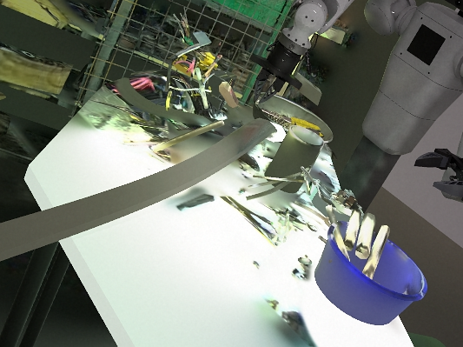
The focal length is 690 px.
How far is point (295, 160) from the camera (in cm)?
155.4
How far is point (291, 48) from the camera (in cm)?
168.6
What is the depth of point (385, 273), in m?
1.394
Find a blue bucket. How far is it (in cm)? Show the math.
Position in the image: (370, 275)
Edge pixels: (330, 225), (397, 316)
Size in the image = sqrt((397 - 330)^2 + (316 - 225)^2) = 113 px
Real size ≈ 20.7 cm
Depth = focal length * real size / size in the image = 690 * 20.7 / 113 = 126.4 cm
